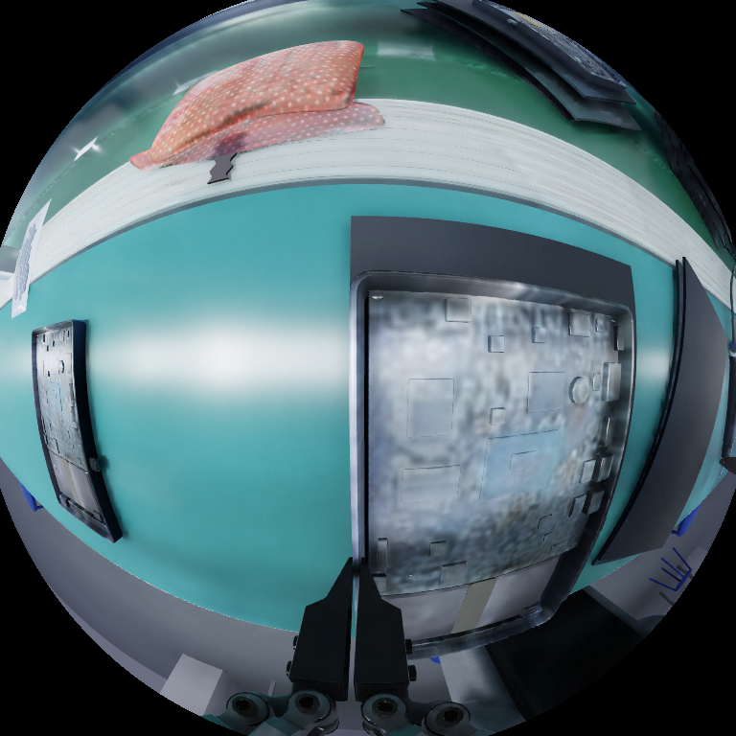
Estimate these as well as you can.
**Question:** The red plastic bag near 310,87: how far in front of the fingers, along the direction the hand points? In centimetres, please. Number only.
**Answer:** 2.9

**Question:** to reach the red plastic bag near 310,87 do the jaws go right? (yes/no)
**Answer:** no

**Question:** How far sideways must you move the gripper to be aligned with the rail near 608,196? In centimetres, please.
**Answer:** 20.5 to the right

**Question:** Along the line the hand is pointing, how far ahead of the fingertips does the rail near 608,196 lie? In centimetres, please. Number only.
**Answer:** 4.5

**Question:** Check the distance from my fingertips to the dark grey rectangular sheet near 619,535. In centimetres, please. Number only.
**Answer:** 26.5

